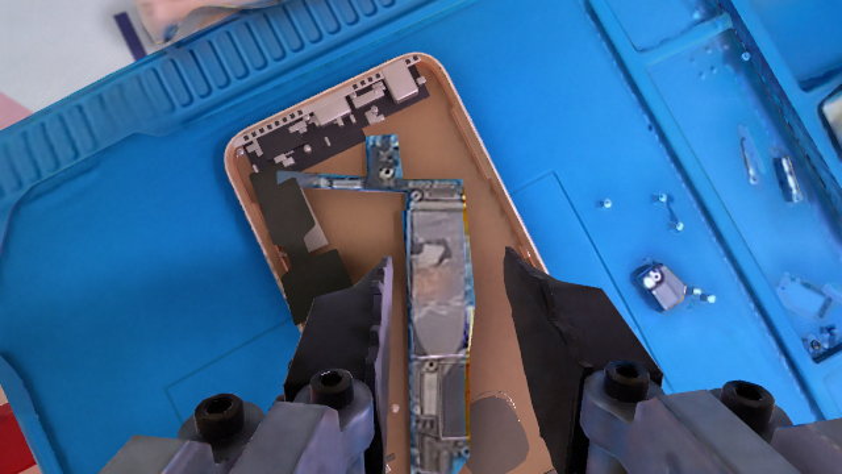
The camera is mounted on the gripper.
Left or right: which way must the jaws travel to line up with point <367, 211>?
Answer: left
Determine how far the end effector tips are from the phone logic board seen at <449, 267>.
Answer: 0.031 m
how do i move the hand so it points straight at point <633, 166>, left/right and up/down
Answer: right by 0.062 m and up by 0.012 m
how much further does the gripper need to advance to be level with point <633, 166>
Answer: 0.048 m
